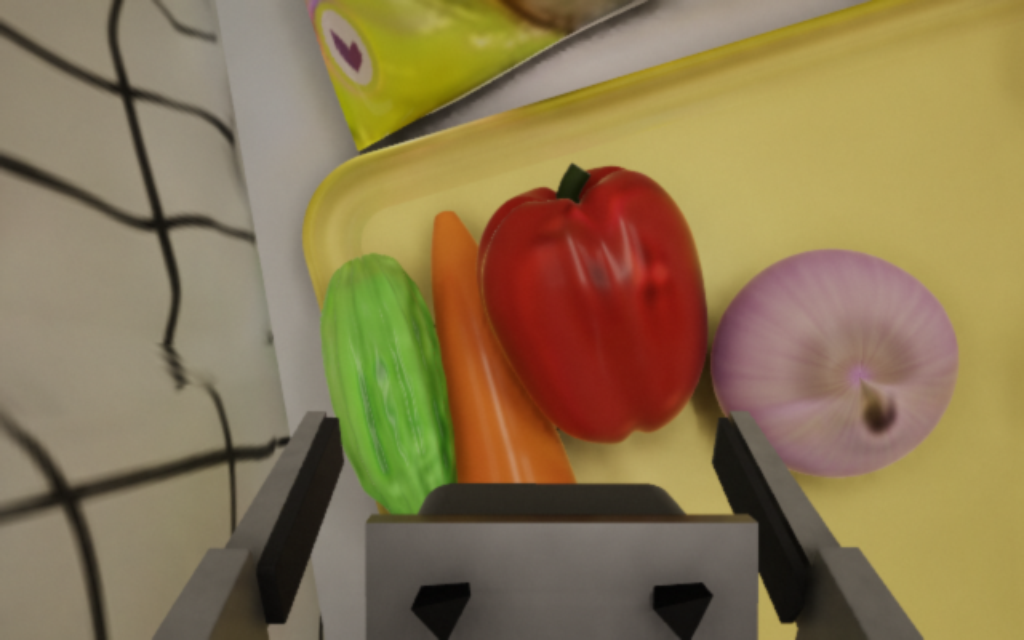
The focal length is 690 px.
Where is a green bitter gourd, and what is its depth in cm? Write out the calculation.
Location: (378, 335)
Opposite edges: (329, 394), (444, 373)
Span in pixels = √((444 - 329)² + (394 - 373)²) = 117 px
Actual span ≈ 4.5 cm
Distance = focal length × actual span / span in pixels = 690 × 4.5 / 117 = 26.5 cm
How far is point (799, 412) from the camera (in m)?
0.228
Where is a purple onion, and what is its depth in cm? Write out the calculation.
Location: (861, 392)
Opposite edges: (745, 283), (926, 436)
Span in pixels = √((926 - 745)² + (436 - 283)²) = 237 px
Actual span ≈ 7.8 cm
Distance = focal length × actual span / span in pixels = 690 × 7.8 / 237 = 22.7 cm
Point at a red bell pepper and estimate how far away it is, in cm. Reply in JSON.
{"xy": [583, 306], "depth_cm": 22.0}
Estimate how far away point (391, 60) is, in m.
0.295
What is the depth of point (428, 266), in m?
0.313
